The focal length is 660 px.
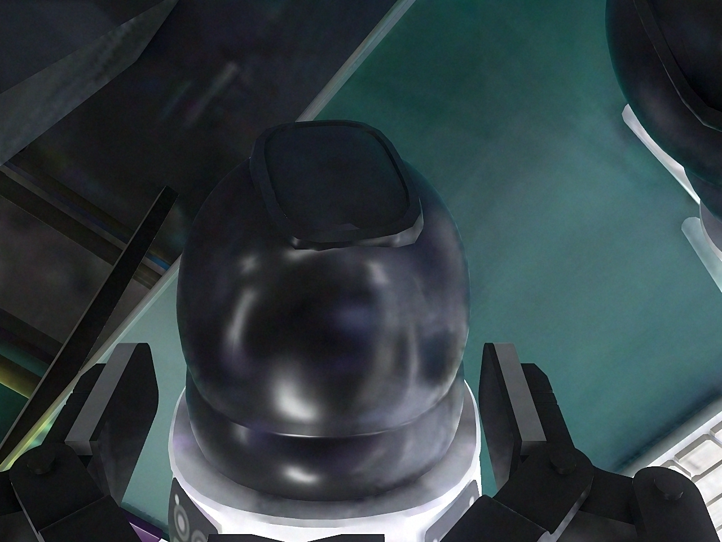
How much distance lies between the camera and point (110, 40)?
69.0cm

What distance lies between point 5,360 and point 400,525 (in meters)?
0.670

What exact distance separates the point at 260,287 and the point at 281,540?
0.071m

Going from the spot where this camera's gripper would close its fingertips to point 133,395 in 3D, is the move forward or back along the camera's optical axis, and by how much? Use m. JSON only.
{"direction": "back", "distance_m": 0.021}

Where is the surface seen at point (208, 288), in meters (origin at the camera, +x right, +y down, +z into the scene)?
(-0.036, 0.004, 0.158)

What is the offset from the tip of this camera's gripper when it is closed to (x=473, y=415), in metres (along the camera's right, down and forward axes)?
(0.046, 0.022, 0.028)

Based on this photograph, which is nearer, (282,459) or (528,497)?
(528,497)

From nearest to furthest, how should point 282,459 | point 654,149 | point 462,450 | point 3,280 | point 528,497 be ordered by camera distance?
1. point 528,497
2. point 282,459
3. point 462,450
4. point 654,149
5. point 3,280

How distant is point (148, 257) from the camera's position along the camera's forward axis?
1030mm

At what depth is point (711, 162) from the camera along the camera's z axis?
0.491 feet

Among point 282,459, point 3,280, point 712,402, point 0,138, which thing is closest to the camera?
point 282,459

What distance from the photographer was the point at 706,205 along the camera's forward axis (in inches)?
7.00

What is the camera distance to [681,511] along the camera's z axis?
119mm

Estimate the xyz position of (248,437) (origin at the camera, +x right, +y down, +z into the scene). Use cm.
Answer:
(-2.8, 4.2, 16.8)

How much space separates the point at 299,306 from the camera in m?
0.149

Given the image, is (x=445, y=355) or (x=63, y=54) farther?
(x=63, y=54)

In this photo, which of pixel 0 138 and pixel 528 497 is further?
pixel 0 138

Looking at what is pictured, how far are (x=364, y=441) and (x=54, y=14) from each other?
22.54 inches

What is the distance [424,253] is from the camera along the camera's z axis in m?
0.158

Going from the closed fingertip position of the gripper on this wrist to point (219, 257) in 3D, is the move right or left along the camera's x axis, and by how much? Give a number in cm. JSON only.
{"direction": "left", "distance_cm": 2.2}

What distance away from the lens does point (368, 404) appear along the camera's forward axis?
0.160m

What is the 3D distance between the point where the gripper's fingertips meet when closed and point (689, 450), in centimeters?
25.7

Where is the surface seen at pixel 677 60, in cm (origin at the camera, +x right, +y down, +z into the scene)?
(6.6, -4.4, 13.9)

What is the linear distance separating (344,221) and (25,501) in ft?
0.277

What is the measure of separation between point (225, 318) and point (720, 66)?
4.62 inches

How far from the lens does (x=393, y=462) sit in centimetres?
17.0

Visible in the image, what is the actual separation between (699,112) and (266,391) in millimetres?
113
